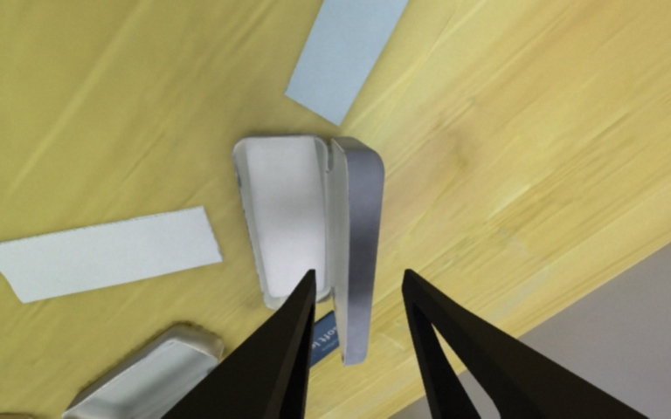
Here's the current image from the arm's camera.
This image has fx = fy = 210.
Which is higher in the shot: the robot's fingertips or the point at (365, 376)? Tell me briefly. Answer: In the shot, the robot's fingertips appear higher than the point at (365, 376).
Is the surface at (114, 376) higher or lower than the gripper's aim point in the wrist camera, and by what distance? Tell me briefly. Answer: A correction of 5.9 inches down.
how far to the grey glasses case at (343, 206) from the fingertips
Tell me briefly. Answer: 2.7 inches.
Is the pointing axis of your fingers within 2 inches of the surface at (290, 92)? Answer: no
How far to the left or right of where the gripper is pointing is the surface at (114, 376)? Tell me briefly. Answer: I'd say 8.6 inches left.
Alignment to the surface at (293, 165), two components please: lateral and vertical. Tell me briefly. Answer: 1.7 inches left and 1.4 inches up, roughly.
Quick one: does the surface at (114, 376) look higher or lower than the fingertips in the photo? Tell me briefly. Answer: In the photo, the surface at (114, 376) appears lower than the fingertips.
